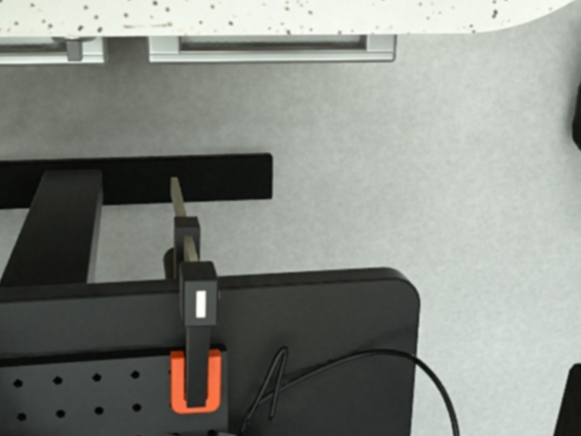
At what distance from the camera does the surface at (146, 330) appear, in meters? 0.515 m
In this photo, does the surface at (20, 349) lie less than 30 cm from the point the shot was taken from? No
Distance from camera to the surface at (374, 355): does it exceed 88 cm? No
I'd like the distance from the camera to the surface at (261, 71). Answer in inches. 46.5 in
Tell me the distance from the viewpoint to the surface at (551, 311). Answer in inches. 55.8 in
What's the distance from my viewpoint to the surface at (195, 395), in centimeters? 50.2 cm
